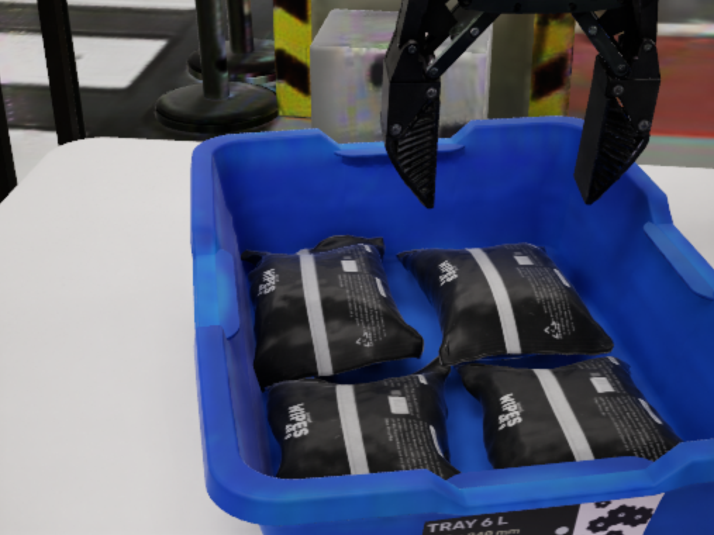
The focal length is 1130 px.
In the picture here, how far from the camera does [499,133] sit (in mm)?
657

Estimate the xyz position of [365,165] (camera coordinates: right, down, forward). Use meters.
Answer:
(0.005, -0.059, 0.652)

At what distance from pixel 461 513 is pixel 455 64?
2124 millimetres

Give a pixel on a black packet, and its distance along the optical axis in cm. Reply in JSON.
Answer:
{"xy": [304, 297], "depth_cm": 56.6}

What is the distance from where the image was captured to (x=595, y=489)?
15.35 inches

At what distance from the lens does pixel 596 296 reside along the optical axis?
621 mm

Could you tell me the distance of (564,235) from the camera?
26.29 inches

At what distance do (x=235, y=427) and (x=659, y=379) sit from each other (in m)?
0.236

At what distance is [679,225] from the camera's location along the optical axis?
716 mm

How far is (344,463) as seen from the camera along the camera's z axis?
0.455 meters

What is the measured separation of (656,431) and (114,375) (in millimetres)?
269

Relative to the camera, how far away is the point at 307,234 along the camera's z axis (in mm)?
660

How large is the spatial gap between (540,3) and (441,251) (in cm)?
18.0

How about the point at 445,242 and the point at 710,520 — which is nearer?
the point at 710,520

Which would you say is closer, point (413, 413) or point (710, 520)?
point (710, 520)

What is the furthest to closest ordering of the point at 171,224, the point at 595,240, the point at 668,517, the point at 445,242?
1. the point at 171,224
2. the point at 445,242
3. the point at 595,240
4. the point at 668,517

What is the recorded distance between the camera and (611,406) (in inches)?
19.15

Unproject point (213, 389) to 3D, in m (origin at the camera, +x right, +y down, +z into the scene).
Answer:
(-0.054, 0.046, 0.426)
